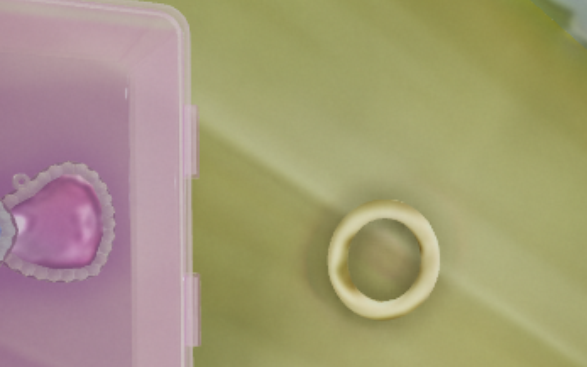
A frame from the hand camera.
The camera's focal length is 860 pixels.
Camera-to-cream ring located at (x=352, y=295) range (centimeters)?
26.7 centimeters
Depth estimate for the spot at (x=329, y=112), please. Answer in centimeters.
27.5 centimeters
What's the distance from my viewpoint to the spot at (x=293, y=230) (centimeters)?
26.9 centimeters
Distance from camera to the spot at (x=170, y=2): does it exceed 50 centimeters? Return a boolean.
false
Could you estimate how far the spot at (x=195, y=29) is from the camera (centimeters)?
26.2 centimeters
